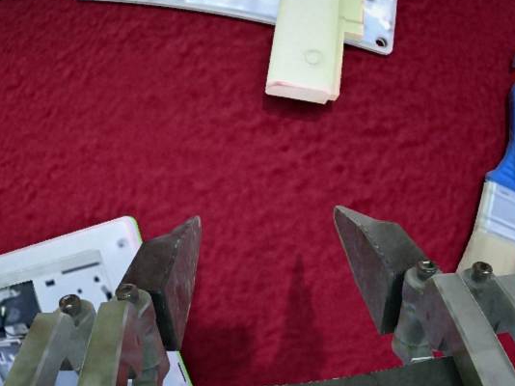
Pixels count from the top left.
To aim at the pale yellow bar located at <321, 29>, must I shift up or down in what my camera sees?
A) down
B) up

B

Relative to the hand, does the pale yellow bar located at <321, 29> fall on the left or right?
A) right
B) left

A

Could you tell me the side and height adjustment to line the gripper up with the spot at <54, 286>?
A) left 11.5 cm / up 5.2 cm
B) left 11.5 cm / down 5.2 cm
C) right 11.5 cm / up 5.2 cm
D) right 11.5 cm / down 5.2 cm

B

how far in front of the tool tip is the blue handled brush located at <513, 183>, along the approach
A) 6.9 cm
B) 4.4 cm

B

Give the straight-line distance between the spot at <204, 213> and the tool tip.
A) 3.0 cm
B) 12.8 cm
C) 6.2 cm

C

